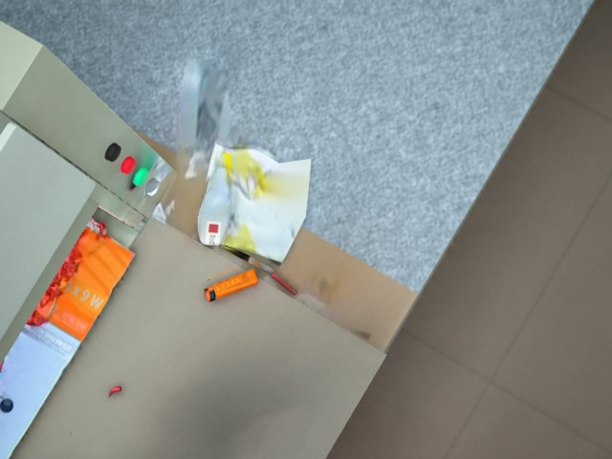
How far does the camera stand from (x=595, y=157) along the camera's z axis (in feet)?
8.219

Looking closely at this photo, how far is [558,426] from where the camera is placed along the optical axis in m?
2.414

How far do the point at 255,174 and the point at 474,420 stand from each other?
854 millimetres

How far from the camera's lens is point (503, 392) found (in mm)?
2442

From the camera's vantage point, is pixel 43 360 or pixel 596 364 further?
pixel 596 364

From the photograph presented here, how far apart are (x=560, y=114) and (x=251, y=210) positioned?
943mm

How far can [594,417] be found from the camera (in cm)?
240.8

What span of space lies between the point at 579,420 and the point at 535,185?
488 millimetres

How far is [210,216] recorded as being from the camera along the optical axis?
183.5 centimetres

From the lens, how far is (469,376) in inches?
96.72

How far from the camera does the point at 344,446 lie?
8.088 ft

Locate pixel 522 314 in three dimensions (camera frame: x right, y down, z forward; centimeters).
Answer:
(44.4, 17.4, 246.6)

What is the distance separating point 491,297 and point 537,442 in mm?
305

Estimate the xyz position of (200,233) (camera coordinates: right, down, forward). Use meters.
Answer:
(-0.161, 0.007, 1.835)

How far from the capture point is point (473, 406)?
2.444 metres

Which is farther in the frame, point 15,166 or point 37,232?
point 37,232

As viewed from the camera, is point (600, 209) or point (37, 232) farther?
point (600, 209)
